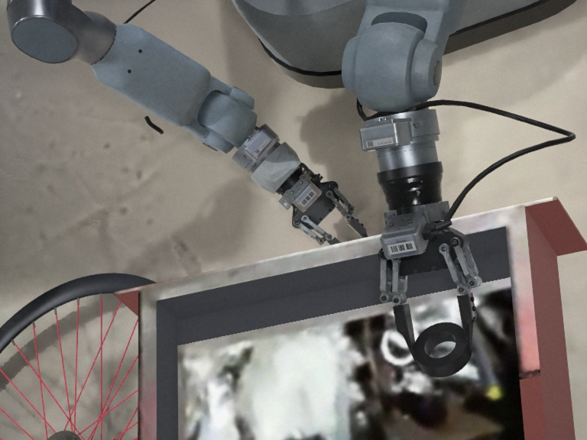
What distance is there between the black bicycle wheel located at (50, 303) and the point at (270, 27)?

55 centimeters.

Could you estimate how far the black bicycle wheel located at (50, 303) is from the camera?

330 centimeters.

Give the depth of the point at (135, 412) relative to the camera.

316 centimeters.

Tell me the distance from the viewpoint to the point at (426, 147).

218 centimeters.

